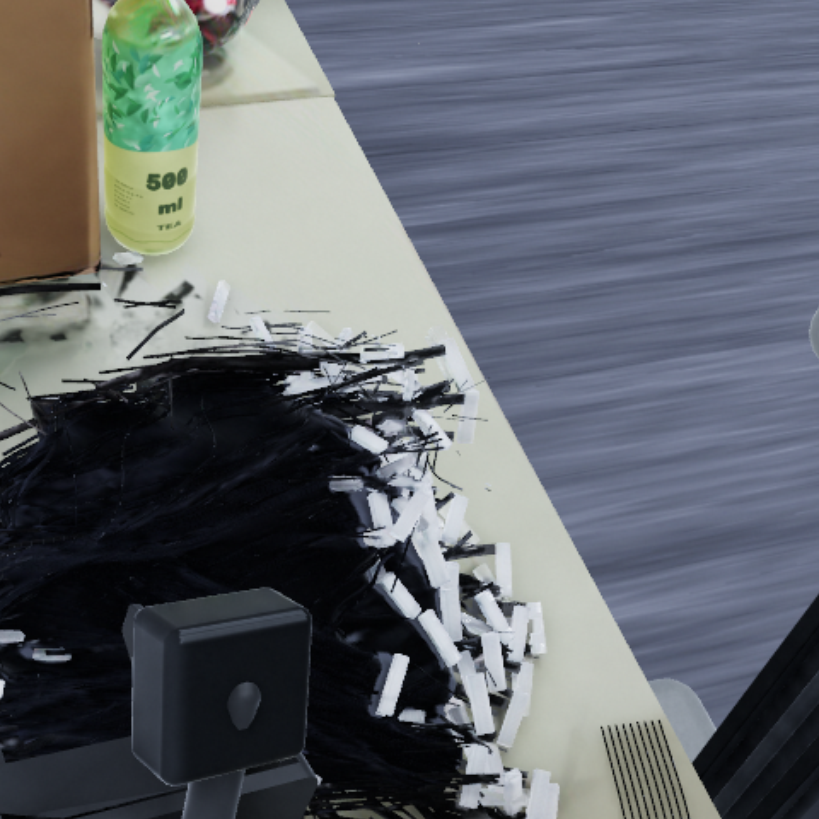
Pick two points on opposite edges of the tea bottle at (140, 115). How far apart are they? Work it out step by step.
Real size ~ 6.2 cm
Endpoints: (102, 115), (199, 115)
Size in pixels = 199 - 102 = 97 px
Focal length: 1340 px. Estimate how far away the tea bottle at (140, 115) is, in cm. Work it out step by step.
Depth = focal length * real size / size in pixels = 1340 * 6.2 / 97 = 85.6 cm
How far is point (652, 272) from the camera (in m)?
2.176
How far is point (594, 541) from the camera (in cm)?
181.0
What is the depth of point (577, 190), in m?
2.280
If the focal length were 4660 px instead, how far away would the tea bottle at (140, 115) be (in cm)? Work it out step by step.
Depth = focal length * real size / size in pixels = 4660 * 6.2 / 97 = 297.9 cm
